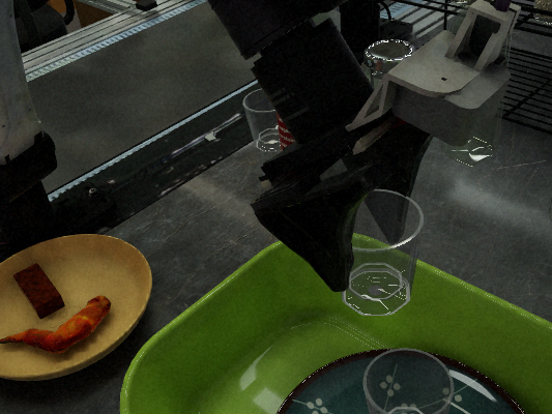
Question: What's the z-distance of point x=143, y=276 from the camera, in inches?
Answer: 27.7

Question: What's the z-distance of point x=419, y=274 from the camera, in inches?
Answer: 23.1

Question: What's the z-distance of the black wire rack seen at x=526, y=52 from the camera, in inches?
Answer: 39.8

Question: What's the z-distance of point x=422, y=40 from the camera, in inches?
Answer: 43.9

